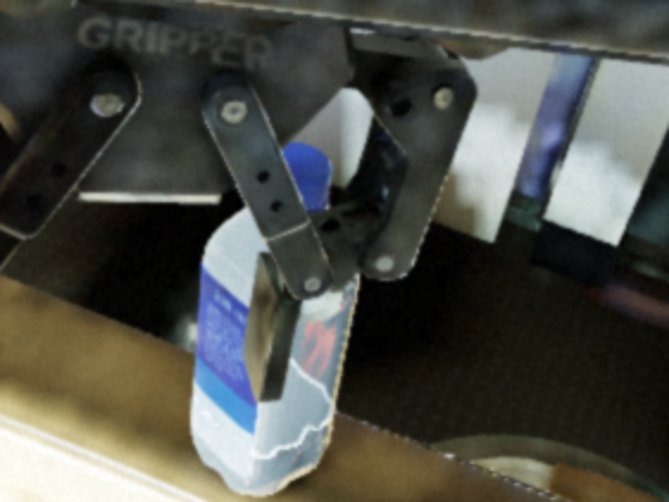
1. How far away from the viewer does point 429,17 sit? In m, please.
0.13
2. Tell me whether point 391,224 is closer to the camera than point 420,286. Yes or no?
Yes
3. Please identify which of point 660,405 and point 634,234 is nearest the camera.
point 660,405
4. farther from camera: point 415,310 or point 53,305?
point 415,310
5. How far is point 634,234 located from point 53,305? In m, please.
1.51
